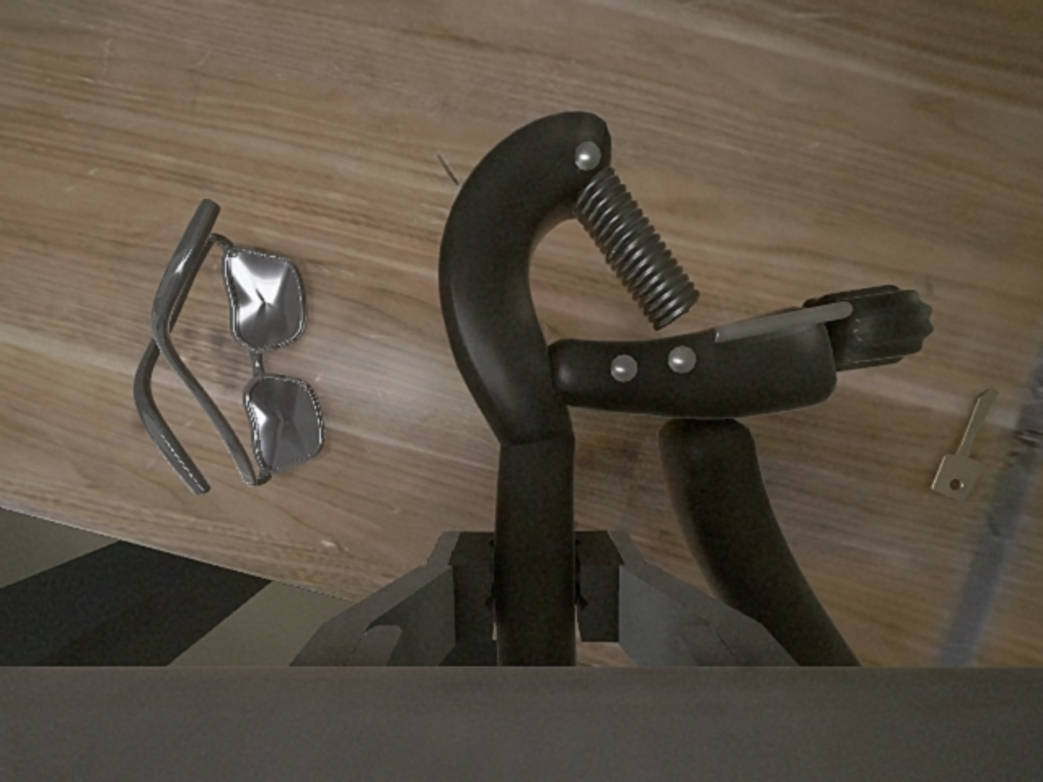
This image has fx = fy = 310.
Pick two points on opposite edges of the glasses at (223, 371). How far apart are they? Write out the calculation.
True size ≈ 12.5 cm
Endpoints: (200, 204), (237, 467)
Size in pixels = √((237 − 200)² + (467 − 204)²) = 266 px
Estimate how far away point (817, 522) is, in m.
0.190
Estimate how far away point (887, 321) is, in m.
0.064
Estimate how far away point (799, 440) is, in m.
0.188
